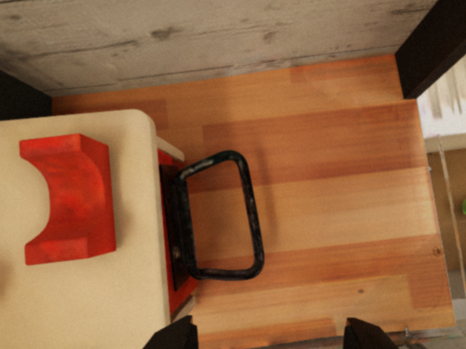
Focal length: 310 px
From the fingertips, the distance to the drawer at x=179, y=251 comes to 15cm.
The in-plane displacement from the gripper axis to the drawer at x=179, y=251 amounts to 6cm to the left and 4cm down.
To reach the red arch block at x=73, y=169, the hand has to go left.
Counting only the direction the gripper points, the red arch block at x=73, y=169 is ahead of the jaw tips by 8cm.
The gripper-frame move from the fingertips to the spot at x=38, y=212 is 13cm to the left, 1cm up and 9cm forward.
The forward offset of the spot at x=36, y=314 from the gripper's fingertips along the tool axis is 7cm.
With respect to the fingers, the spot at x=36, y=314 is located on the left.
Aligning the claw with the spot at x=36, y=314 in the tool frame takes 13cm to the left and 5cm down.
